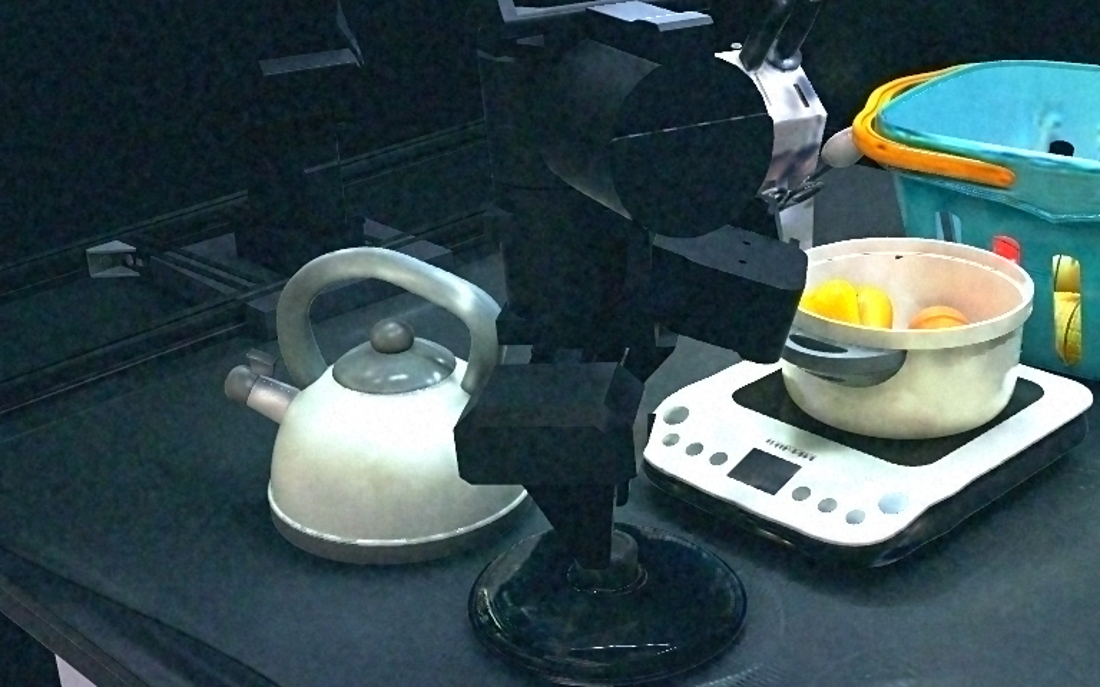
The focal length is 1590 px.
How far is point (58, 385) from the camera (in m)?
0.880
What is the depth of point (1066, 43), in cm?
108.1
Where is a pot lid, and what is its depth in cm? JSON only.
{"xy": [555, 608], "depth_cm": 63.6}
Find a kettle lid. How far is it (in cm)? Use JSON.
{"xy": [400, 358], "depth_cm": 71.5}
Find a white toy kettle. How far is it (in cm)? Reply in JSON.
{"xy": [384, 473], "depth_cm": 69.2}
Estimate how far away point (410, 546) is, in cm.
69.7
